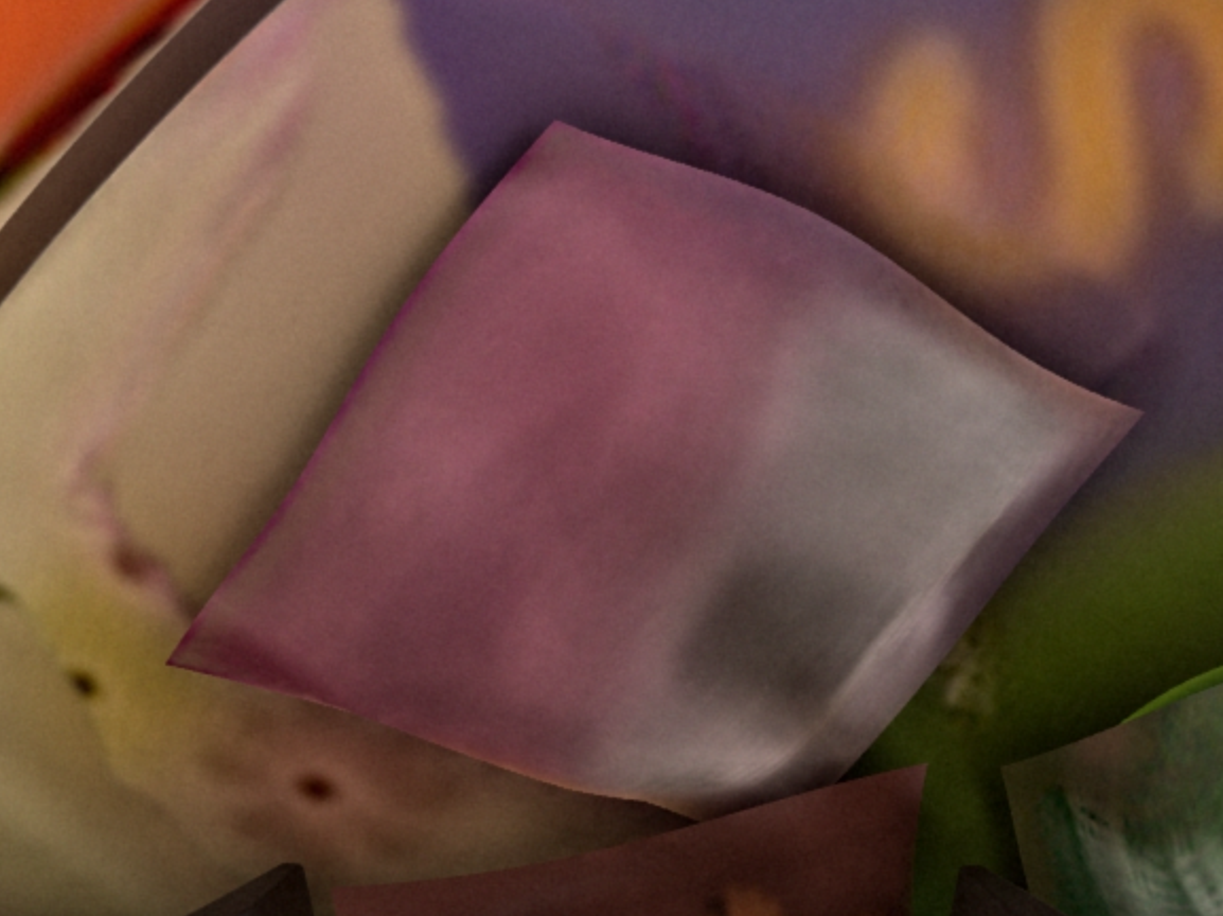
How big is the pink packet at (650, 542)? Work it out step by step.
True size: about 6.6 cm
Edge pixels: (501, 767), (854, 237)
Apparent size = sqrt((854 - 501)^2 + (767 - 237)^2) = 637 px
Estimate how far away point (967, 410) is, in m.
0.101
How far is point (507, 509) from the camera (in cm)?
9.7
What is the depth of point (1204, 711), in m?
0.112
